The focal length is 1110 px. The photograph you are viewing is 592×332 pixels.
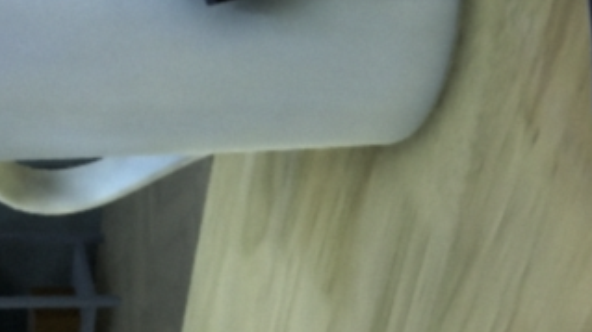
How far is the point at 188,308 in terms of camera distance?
0.492m

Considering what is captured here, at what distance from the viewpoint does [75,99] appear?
239 mm

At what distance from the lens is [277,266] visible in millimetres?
382

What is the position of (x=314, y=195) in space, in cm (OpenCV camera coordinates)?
(0.6, 0.9, 35.2)

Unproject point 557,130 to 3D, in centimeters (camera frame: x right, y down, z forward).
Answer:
(5.2, -0.7, 22.9)

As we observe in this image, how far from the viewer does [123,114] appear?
0.246m

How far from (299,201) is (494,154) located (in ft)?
0.396

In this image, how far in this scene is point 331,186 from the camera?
33.9 centimetres

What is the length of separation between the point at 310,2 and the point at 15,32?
0.214 feet

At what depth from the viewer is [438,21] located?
26.3cm

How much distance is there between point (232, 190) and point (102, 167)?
0.113 metres

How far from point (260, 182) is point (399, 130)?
0.415 ft

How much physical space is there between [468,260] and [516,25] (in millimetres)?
54

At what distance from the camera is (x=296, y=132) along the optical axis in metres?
0.270

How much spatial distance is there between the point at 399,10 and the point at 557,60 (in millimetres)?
43

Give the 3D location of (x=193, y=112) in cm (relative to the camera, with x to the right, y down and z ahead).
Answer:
(-2.3, -1.2, 25.2)

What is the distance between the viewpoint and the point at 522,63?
0.795 ft

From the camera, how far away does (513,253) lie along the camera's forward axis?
0.243 meters
